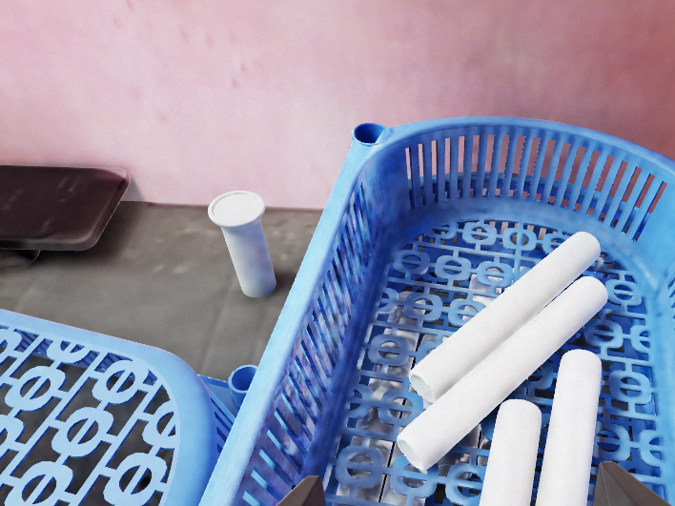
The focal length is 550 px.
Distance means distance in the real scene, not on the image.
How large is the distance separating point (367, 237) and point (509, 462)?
0.15 meters

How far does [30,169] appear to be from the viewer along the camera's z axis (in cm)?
44.5

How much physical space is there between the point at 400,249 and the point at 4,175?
0.29 metres

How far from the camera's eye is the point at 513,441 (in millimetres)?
218

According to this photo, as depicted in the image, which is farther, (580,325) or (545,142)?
(545,142)

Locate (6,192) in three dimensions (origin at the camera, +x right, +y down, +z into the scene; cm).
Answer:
(-21.6, -3.7, 42.7)

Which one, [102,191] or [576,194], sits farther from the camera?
[102,191]

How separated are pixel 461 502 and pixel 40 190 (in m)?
0.35

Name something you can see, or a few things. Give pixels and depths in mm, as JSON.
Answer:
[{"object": "blue plastic tray", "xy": [211, 397], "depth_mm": 261}, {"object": "blue plastic basket", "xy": [352, 267], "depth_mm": 290}, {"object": "black phone", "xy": [36, 204], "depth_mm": 415}, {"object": "white tube", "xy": [579, 297], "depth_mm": 268}]

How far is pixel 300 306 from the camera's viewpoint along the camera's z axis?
0.772 feet

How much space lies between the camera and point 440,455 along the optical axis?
0.23m

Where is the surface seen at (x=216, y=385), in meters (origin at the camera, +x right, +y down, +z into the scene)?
(-0.065, 0.076, 0.321)

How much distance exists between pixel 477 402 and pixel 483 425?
21mm

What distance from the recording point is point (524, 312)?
0.27 m

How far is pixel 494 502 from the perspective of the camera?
0.666 feet

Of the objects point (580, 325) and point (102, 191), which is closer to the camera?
point (580, 325)

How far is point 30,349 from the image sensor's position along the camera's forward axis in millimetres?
277

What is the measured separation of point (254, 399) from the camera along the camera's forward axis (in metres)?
0.21
